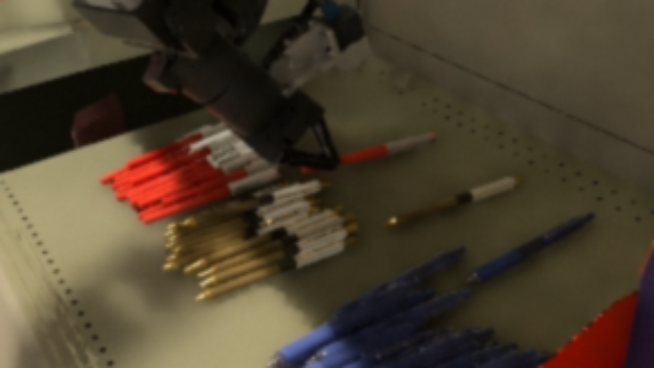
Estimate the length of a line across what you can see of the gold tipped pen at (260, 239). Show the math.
Actual span ≈ 14.5 cm
Edges: (191, 268), (343, 207)
Apparent span = √((343 - 191)² + (268 - 207)²) = 164 px
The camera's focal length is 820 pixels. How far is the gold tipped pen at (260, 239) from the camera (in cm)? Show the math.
Distance = focal length · actual span / apparent span = 820 · 14.5 / 164 = 72.5 cm
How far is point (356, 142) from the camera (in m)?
0.834
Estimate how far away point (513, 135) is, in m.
0.805
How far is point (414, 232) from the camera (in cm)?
69.2
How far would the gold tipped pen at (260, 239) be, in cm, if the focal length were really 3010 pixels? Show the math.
Distance = focal length · actual span / apparent span = 3010 · 14.5 / 164 = 266.1 cm
